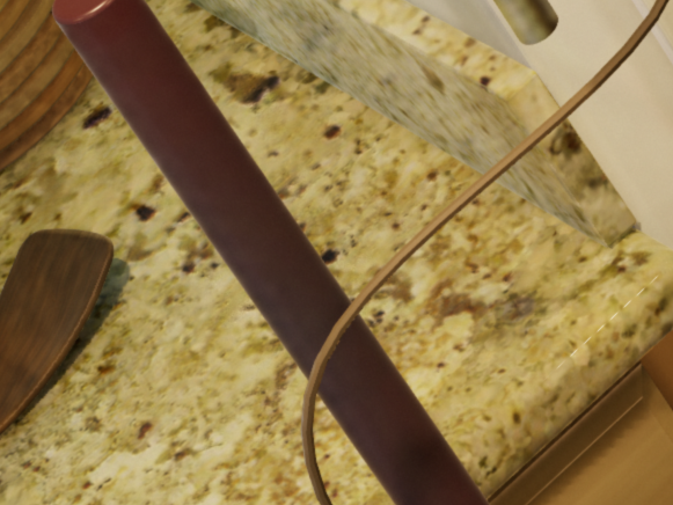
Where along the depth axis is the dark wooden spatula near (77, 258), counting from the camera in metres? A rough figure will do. Along the camera's viewing axis, the dark wooden spatula near (77, 258) is 2.2 m out.
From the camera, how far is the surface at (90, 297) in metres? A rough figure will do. Seen from the camera, the surface at (90, 297) lies at a depth of 2.2 m.
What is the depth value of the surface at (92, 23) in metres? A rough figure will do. From the lens, the surface at (92, 23) is about 1.4 m away.
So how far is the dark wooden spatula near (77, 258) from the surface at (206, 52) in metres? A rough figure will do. Between the dark wooden spatula near (77, 258) and the surface at (206, 52), the distance is 0.2 m.
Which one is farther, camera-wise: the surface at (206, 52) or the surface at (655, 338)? As for the surface at (206, 52) and the surface at (655, 338), the farther away is the surface at (206, 52).
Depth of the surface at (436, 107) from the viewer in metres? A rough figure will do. The distance between the lens and the surface at (436, 107) is 2.1 m.
